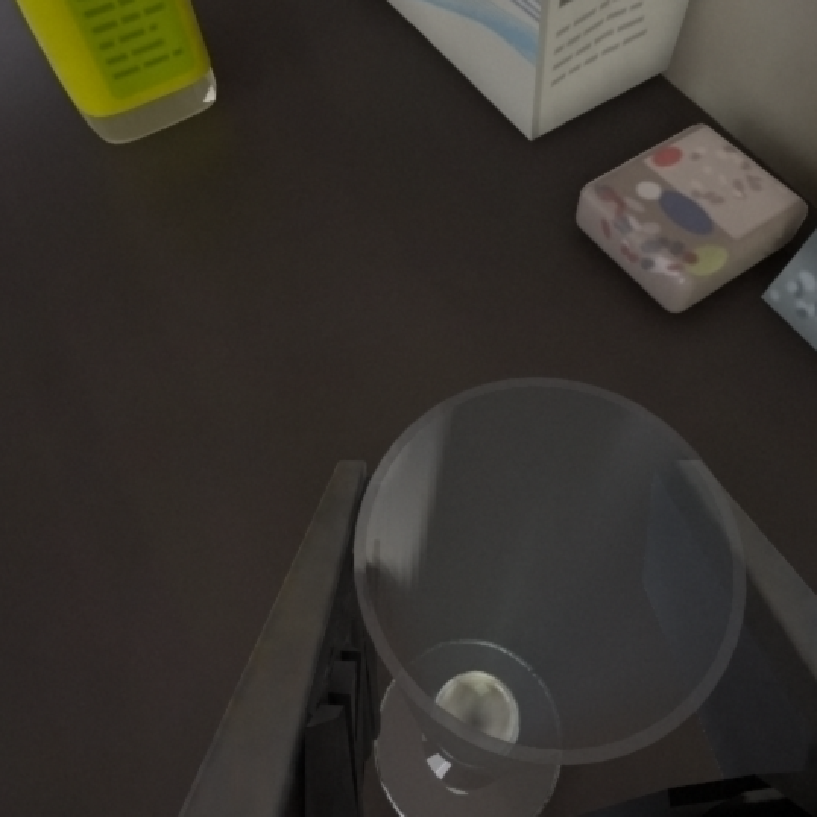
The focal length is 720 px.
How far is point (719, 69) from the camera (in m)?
0.284
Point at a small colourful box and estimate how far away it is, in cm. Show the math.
Pixel: (681, 257)
Opposite edges: (614, 261), (759, 166)
Apparent size = √((759 - 614)² + (261 - 166)²) = 173 px
Real size ≈ 6.1 cm
Depth = focal length · real size / apparent size = 720 · 6.1 / 173 = 25.4 cm
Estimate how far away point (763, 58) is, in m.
0.265
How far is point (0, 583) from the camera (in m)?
0.201
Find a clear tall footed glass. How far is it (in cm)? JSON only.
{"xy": [503, 644], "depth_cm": 14.6}
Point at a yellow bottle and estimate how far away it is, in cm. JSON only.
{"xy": [107, 32], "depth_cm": 24.8}
